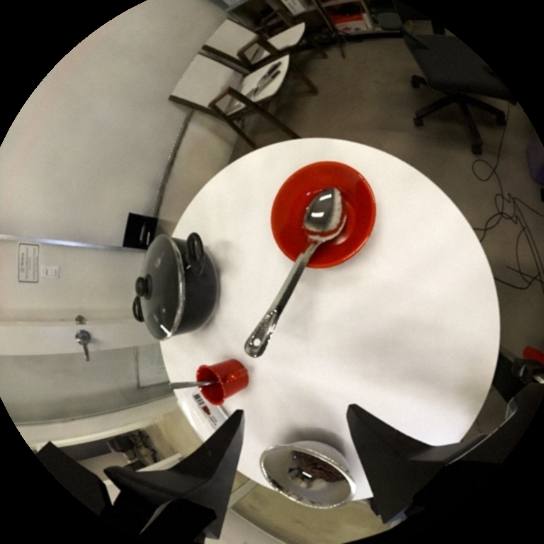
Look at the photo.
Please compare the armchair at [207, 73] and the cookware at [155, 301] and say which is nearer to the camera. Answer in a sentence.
Of the armchair at [207, 73] and the cookware at [155, 301], the one in front from the camera's view is the cookware.
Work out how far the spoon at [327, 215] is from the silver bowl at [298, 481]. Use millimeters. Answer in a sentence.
distance from the spoon at [327, 215] to the silver bowl at [298, 481] is roughly 551 mm
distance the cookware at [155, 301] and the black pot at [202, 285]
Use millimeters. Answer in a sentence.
Measured in 3D, the distance from the cookware at [155, 301] to the black pot at [202, 285] is 110 mm.
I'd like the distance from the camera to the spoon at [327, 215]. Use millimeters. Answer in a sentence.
The spoon at [327, 215] is at a depth of 319 mm.
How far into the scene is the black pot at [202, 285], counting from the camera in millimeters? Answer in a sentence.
The black pot at [202, 285] appears at a camera distance of 410 mm.
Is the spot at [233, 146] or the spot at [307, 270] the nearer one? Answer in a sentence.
Out of the spot at [233, 146] and the spot at [307, 270], closest to the camera is the spot at [307, 270].
